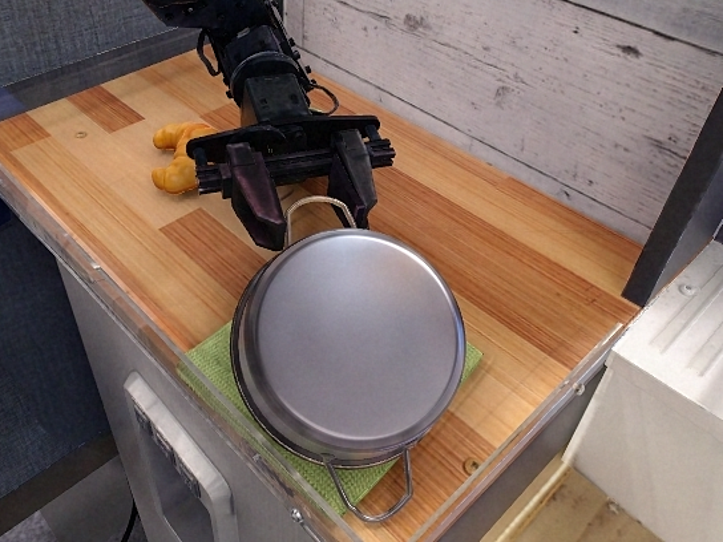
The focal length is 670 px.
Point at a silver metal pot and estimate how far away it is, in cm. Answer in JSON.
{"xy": [359, 356], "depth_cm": 25.3}
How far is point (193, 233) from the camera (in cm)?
38.2
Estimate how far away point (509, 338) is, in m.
0.326
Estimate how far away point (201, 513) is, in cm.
55.7
